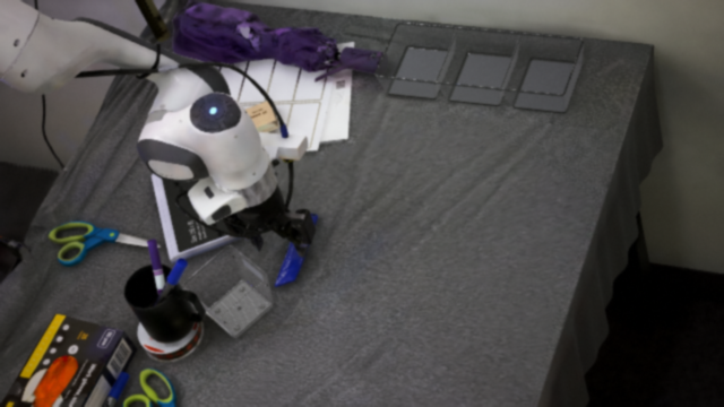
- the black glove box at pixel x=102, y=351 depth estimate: 2.51 metres.
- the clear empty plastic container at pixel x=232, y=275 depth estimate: 2.58 metres.
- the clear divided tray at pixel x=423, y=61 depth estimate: 2.79 metres.
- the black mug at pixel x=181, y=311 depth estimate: 2.48 metres.
